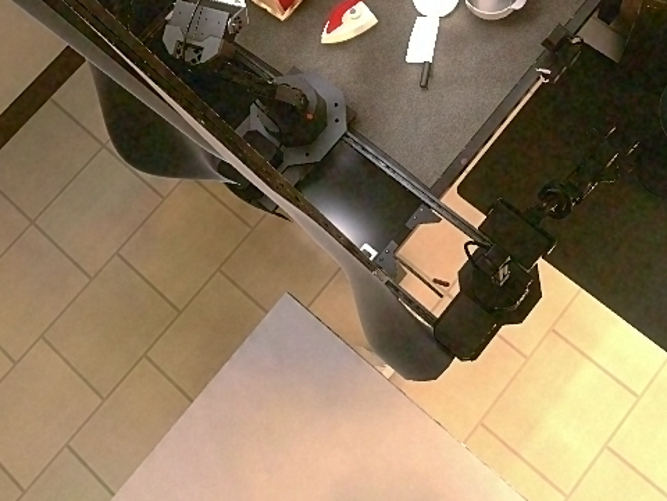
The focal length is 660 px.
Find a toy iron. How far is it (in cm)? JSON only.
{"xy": [335, 31], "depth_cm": 144.5}
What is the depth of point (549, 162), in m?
2.13
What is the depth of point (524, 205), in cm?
210.4
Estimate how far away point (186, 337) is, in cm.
209.8
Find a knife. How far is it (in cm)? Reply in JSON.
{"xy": [424, 25], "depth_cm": 145.3}
